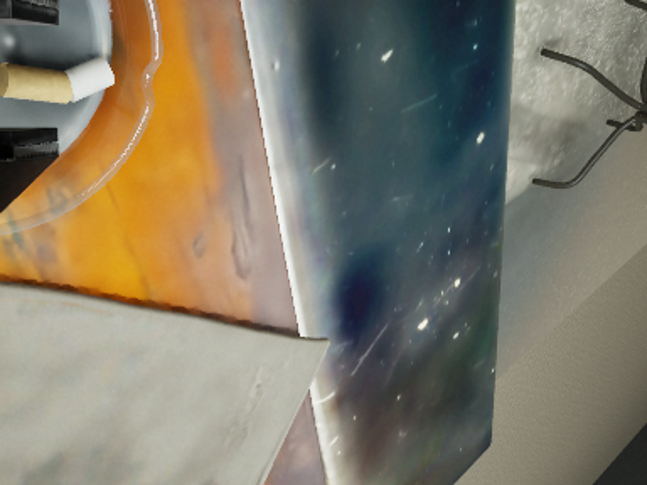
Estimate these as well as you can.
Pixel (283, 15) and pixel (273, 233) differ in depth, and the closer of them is pixel (273, 233).
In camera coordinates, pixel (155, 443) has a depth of 331mm.
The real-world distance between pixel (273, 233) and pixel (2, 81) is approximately 155mm.
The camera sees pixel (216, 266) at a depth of 316mm.
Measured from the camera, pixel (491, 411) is 1274mm away.
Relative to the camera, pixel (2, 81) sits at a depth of 206mm.
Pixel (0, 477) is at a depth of 276mm.
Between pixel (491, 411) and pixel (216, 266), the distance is 1070mm.
